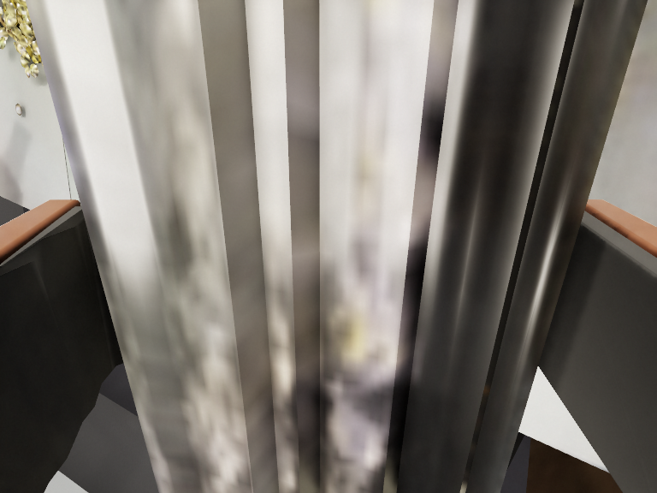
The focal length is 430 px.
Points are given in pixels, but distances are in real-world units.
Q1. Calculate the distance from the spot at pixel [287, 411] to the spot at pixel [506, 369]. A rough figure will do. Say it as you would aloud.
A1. Three centimetres

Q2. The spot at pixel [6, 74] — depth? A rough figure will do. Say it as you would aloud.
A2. Forty-seven centimetres

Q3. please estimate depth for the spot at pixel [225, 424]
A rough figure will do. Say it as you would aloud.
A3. Six centimetres

